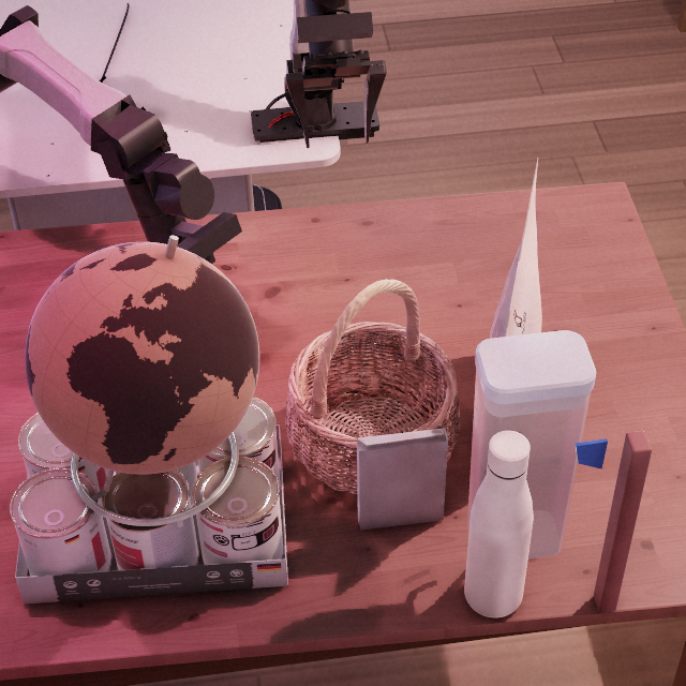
The vector from the brown wicker basket at (x=412, y=346) to the white bottle at (x=507, y=548) has a length of 0.30 m.
Relative to the camera, the white bottle at (x=507, y=548) sits at a depth of 1.44 m.
The z-distance from the camera to the brown globe at (x=120, y=331) is 1.32 m.
Relative to the brown wicker basket at (x=412, y=346), point (x=423, y=118) is further back by 1.81 m.
The scene depth at the white box at (x=387, y=486) is 1.58 m.
The depth gap between point (x=33, y=654) and the farther point (x=595, y=206) is 0.53 m.
